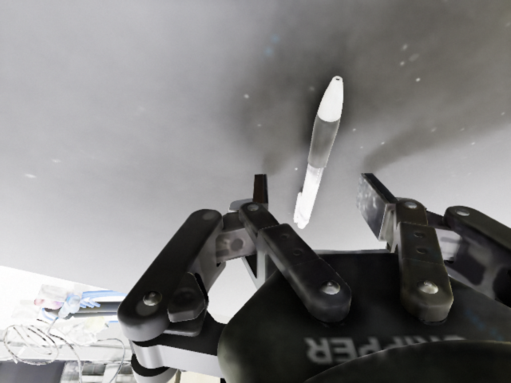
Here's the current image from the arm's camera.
- What lateral offset separates the point at x=478, y=163 from the gripper's fingertips, in centimeters?
- right by 10.0 cm
- Based on the hand-eye camera, up or down to aim at the point at x=112, y=289?
- down
- Camera view: the point at x=112, y=289 left or right of the gripper?
- left
- Does the end effector need a leftward or rightward shift to align with the point at x=202, y=163?
- left
- How far does the camera sit from the point at x=478, y=163, in centimeters?
- 17.4 cm
- What is the depth gap between the gripper fingertips and the point at x=112, y=289, along the approach direction only, in centimeters?
- 15.5 cm
- How much approach distance remains between the fingertips and the point at x=202, y=163, in centimeters?
- 0.6 cm
